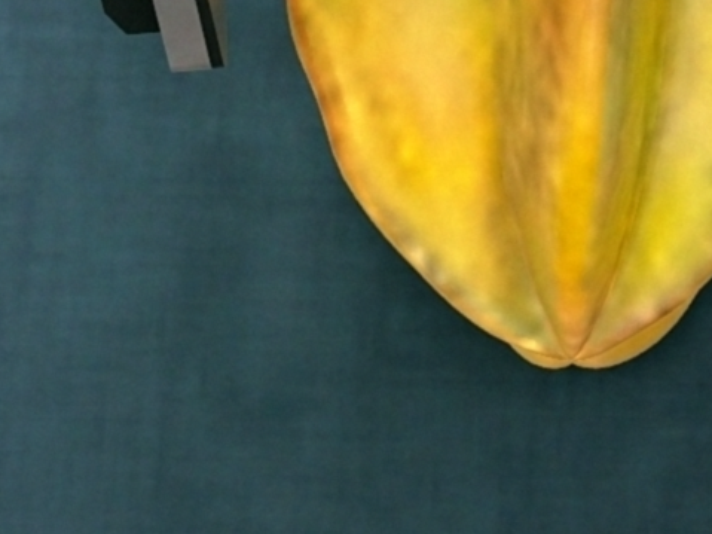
The spot at pixel [345, 167] appears at a camera distance of 54 cm.
The spot at pixel [381, 286] sits 57 cm from the camera.
The spot at pixel [656, 310] lies at a distance from the spot at pixel [277, 164] of about 7 cm.
The camera's distance to the spot at pixel [656, 310] comes out to 54 cm.
Looking through the camera, the spot at pixel [266, 283] is about 58 cm away.
Along the camera's viewing axis, the spot at pixel [37, 533] is 57 cm out.
The spot at pixel [266, 283] lies at a distance from the spot at pixel [37, 533] of about 4 cm.
